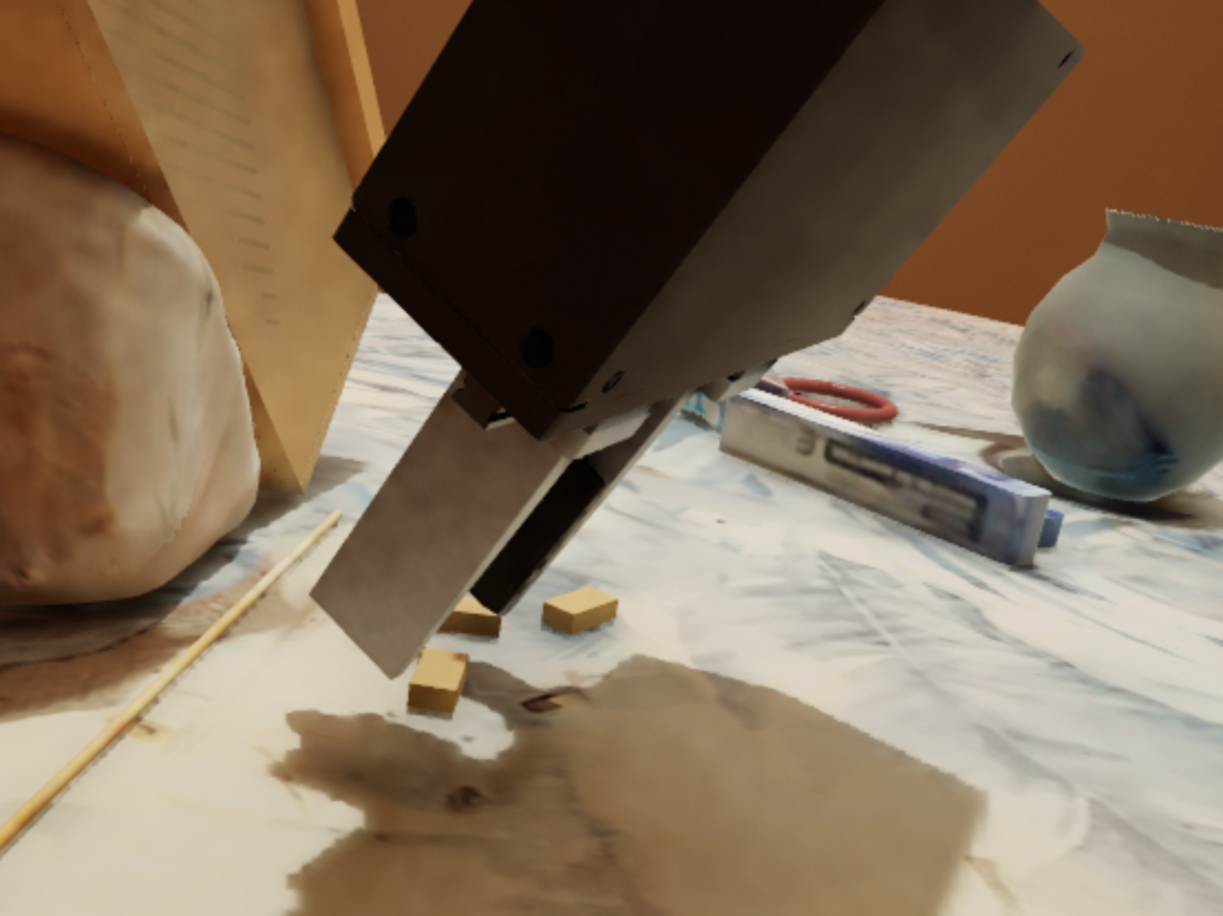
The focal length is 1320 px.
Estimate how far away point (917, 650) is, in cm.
36.7
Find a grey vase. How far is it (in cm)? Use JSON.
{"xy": [1179, 327], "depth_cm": 54.0}
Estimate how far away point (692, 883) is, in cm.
23.7
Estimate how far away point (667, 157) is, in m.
0.16
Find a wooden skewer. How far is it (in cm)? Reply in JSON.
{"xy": [78, 760], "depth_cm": 23.7}
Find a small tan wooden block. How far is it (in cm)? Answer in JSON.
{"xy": [449, 678], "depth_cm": 28.6}
